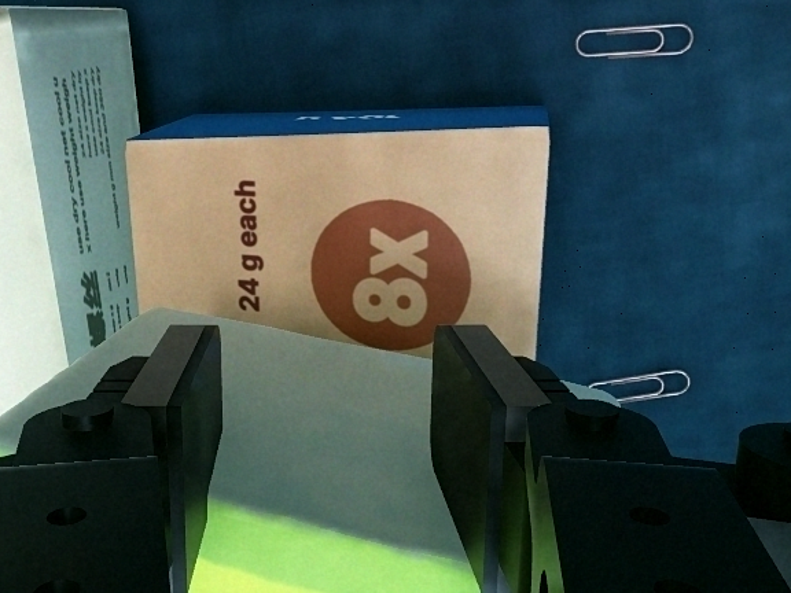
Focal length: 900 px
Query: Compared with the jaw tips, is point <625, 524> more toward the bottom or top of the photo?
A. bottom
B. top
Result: A
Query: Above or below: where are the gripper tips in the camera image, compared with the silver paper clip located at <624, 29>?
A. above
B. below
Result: B
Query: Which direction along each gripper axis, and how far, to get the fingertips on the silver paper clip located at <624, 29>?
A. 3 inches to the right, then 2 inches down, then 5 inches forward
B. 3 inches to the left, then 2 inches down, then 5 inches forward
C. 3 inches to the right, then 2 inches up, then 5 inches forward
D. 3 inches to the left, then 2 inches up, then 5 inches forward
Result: C
